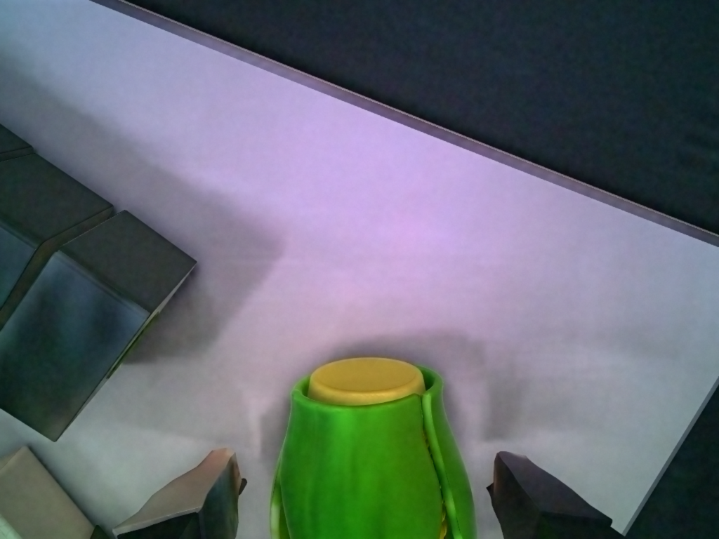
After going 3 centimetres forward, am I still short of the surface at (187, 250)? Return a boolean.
False

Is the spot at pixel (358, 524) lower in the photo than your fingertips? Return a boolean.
True

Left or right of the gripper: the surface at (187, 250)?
Left

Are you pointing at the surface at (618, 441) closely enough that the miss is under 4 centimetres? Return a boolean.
False

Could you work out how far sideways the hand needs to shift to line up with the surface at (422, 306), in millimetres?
Right 14 millimetres

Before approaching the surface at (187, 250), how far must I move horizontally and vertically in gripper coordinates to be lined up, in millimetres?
Left 44 millimetres; up 54 millimetres

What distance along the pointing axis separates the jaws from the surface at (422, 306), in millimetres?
11 millimetres

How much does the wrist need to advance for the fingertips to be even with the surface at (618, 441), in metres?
0.010 metres

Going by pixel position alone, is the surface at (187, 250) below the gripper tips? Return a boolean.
False

